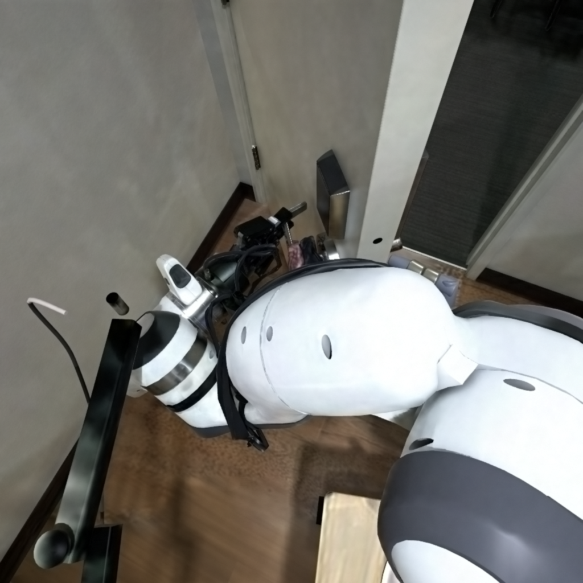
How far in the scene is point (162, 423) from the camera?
1.467 metres

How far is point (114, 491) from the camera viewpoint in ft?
4.542

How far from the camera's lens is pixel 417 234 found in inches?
68.00

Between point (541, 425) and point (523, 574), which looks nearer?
point (523, 574)

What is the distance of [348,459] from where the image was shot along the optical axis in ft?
4.536

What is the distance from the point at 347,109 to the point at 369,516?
0.626 m

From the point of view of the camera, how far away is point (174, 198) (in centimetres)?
135.8

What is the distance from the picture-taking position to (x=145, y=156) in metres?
1.149

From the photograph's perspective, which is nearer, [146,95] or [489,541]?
[489,541]

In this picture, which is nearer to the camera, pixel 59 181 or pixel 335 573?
pixel 335 573

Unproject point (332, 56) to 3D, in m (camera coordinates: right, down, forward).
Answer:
(0.036, -0.207, 0.355)

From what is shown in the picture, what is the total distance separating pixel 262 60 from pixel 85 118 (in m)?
0.442

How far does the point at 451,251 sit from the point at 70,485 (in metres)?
1.630

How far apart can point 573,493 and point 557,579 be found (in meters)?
0.037

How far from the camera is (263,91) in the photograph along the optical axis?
874 millimetres

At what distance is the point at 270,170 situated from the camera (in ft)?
4.049

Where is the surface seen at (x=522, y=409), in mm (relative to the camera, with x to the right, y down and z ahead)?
(119, 60, 206)
